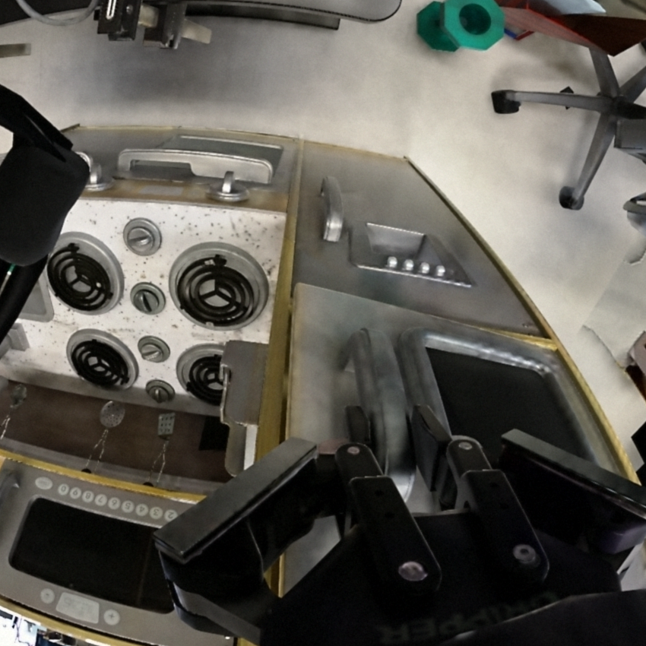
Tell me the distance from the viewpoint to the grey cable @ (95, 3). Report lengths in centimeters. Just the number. 15.6
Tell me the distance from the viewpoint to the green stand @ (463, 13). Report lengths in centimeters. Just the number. 58.8
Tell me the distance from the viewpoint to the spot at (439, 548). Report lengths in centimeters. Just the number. 7.6
